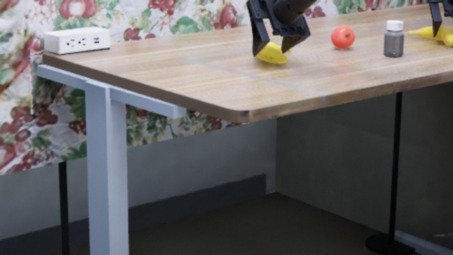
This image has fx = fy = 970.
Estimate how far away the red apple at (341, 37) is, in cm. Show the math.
True size ~ 5.6 cm
Endpoints: (334, 45), (351, 28)
Size in the image = sqrt((351 - 334)**2 + (45 - 28)**2) = 24 px
Depth = focal length * true size / size in the image = 970 * 5.6 / 24 = 226.3 cm
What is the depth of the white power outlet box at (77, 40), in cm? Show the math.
True size ~ 15.4 cm
Endpoints: (44, 44), (110, 37)
Size in the image = sqrt((110 - 44)**2 + (44 - 37)**2) = 66 px
Depth = focal length * true size / size in the image = 970 * 15.4 / 66 = 226.3 cm
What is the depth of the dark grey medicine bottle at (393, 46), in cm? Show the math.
True size ~ 6.0 cm
Endpoints: (393, 57), (394, 31)
Size in the image = sqrt((394 - 393)**2 + (57 - 31)**2) = 26 px
Depth = focal length * true size / size in the image = 970 * 6.0 / 26 = 223.8 cm
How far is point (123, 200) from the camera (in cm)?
211.2
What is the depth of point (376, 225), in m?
3.562
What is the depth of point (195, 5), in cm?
254.2
